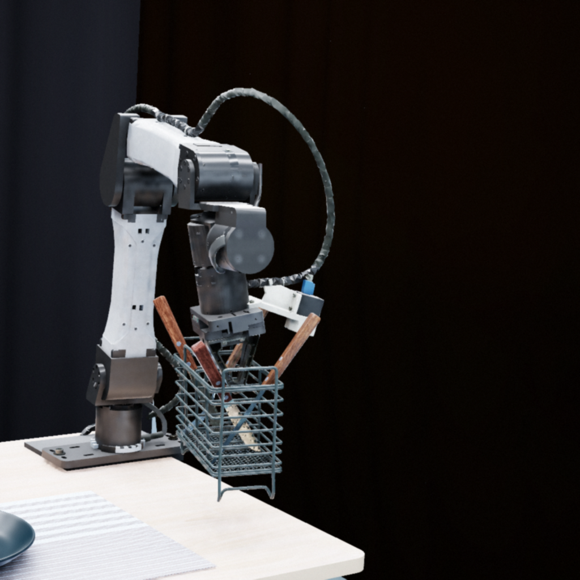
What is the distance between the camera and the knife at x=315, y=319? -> 1.59 m
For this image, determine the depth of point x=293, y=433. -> 3.49 m
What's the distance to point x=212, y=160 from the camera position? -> 1.59 m
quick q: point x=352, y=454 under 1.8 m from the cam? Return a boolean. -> false
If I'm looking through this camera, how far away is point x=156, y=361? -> 1.89 m
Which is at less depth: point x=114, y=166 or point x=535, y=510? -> point x=114, y=166
